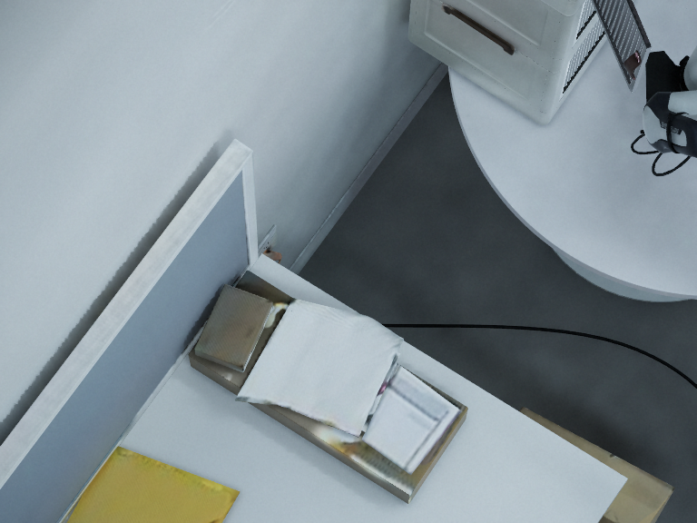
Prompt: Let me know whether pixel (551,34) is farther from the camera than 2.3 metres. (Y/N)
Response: Y

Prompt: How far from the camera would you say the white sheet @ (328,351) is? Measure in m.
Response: ~4.51 metres

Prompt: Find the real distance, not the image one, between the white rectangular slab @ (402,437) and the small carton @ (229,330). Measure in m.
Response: ~0.34 metres

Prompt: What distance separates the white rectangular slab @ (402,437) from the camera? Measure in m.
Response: ~4.48 metres

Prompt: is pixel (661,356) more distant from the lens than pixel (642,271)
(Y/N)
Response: Y

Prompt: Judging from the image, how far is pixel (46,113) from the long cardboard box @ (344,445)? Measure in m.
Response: ~1.32 metres

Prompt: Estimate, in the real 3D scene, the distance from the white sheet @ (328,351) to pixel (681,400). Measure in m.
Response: ~1.11 metres

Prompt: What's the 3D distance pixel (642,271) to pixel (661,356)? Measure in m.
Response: ~0.76 metres

